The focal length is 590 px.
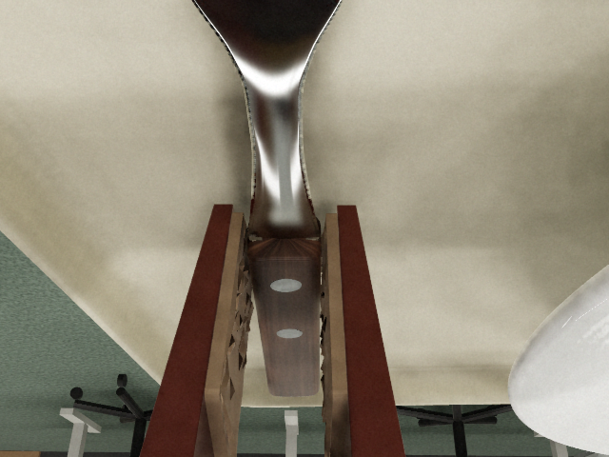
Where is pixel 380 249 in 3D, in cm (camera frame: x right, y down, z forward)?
(1.7, 0.5, 13.6)

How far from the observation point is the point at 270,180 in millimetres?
86

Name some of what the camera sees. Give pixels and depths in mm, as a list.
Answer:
- fork (256, 29): 64 mm

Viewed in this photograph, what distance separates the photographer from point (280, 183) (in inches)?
3.40

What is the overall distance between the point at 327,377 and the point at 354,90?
43 mm

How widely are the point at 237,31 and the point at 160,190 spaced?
56 mm

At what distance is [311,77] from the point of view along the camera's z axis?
8.8cm

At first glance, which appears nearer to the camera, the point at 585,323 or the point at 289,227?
the point at 585,323

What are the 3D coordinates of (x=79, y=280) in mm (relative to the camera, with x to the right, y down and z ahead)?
(-48, 11, 126)

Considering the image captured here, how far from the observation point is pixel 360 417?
0.074 m

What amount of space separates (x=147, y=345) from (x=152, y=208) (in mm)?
62

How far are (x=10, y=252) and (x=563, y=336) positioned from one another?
171.7 cm

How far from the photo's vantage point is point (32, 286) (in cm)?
177.4

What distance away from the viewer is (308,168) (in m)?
0.108

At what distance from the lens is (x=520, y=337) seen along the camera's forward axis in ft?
0.617

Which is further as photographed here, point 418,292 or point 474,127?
point 418,292

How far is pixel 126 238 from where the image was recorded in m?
0.131

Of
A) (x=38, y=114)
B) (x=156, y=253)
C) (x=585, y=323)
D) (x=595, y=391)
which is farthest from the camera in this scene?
(x=156, y=253)
